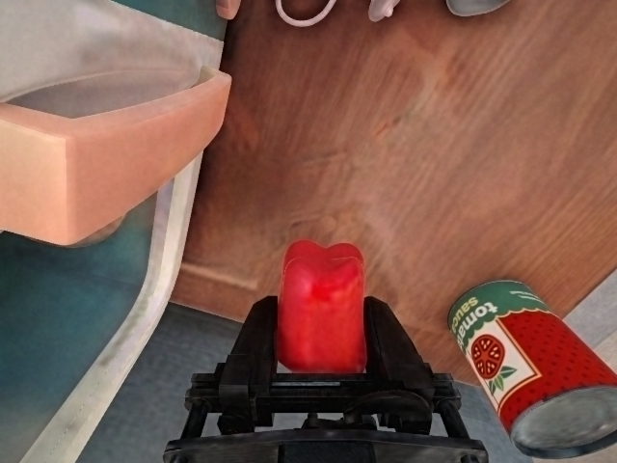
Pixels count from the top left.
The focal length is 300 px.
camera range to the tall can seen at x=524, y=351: 16.1 centimetres.
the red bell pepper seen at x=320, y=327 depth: 12.1 centimetres.
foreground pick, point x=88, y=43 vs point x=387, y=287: Point x=88, y=43.
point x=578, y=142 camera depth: 16.3 centimetres.
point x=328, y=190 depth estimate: 17.6 centimetres.
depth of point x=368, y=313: 13.3 centimetres.
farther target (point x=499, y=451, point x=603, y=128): Point x=499, y=451.
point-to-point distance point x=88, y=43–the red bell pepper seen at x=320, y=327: 10.9 centimetres.
